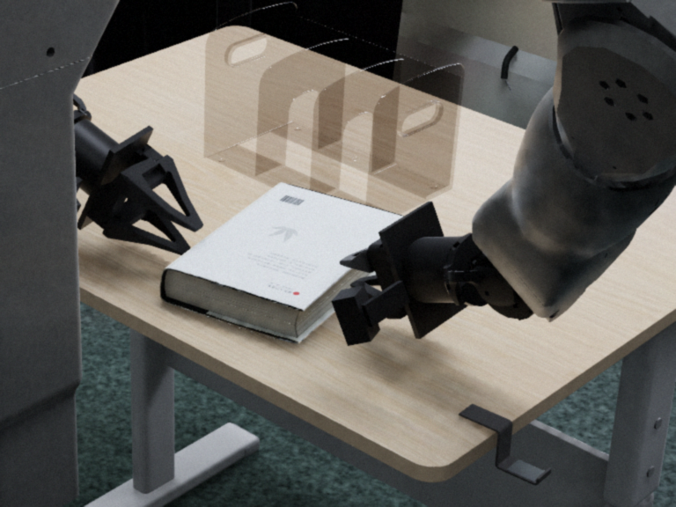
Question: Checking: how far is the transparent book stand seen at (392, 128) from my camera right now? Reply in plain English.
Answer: About 1.71 m from the camera.

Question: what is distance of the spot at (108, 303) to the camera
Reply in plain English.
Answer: Looks like 1.60 m.

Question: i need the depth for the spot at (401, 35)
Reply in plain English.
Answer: It's about 3.44 m away.

